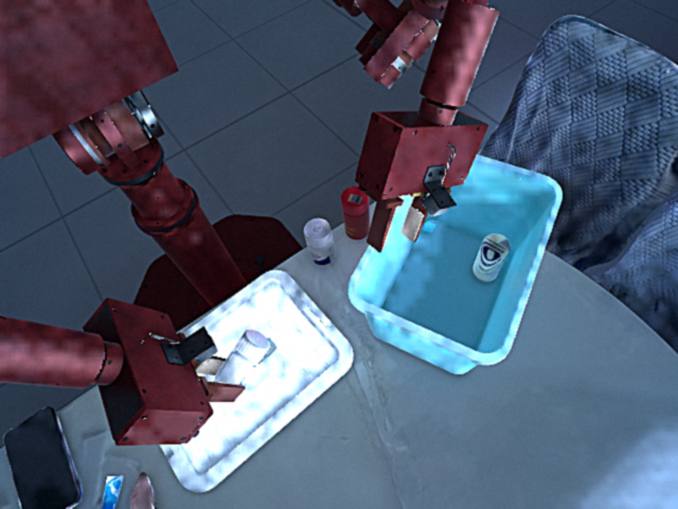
In this photo, of the red bottle at column 352, row 225 and the white bottle at column 251, row 340, the one closer to the camera is the white bottle.
Measured from the camera, the dark phone at column 56, row 471 is 62.9 centimetres away.
Measured in 3D, the distance from the dark phone at column 56, row 471 to the white bottle at column 251, row 340 is 41.8 centimetres.
Between the spot at column 375, row 358 and the spot at column 24, row 333, the one that lies farther from the camera is the spot at column 375, row 358.
The difference in camera distance, the spot at column 315, row 176 minus the spot at column 460, row 333, is 117.3 centimetres.
